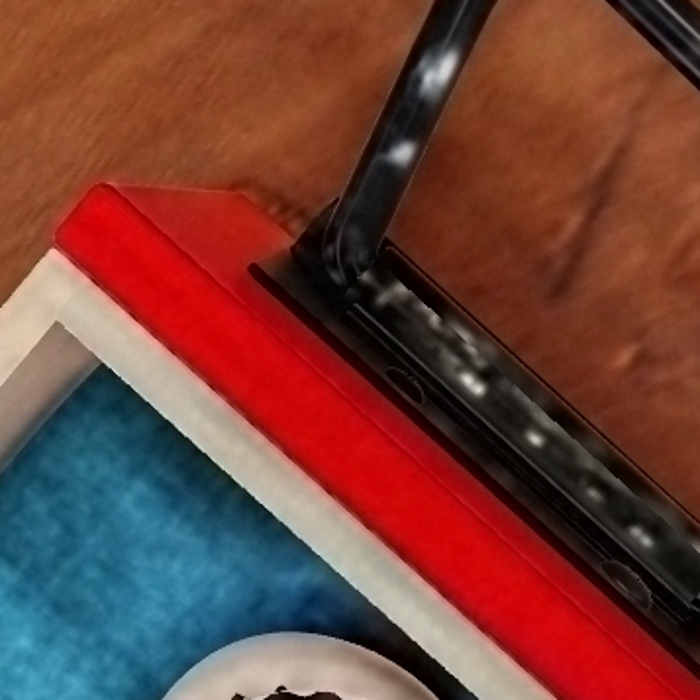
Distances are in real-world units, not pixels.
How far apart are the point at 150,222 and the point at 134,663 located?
0.231ft

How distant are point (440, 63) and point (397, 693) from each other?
0.082 meters

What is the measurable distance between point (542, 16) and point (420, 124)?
50mm

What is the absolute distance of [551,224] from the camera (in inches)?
9.06

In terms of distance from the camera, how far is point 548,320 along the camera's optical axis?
232mm

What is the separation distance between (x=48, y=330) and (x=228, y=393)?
0.067 feet

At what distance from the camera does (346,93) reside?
0.758 ft

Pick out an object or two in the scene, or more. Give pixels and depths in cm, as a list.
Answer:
- drawer (455, 463): 16.8 cm

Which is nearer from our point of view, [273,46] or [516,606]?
[516,606]

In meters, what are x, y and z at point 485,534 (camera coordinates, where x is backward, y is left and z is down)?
(-0.149, -0.014, 0.020)

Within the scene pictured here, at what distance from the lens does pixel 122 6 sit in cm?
23.3

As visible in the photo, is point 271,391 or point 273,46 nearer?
point 271,391

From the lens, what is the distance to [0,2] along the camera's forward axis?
0.234m

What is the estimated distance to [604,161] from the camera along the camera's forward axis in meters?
0.228

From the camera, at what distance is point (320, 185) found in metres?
0.233

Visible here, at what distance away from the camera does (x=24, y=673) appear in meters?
0.194

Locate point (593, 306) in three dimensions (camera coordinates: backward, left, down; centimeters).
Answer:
(-23.1, -4.0, -0.7)

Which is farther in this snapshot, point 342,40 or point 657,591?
point 342,40
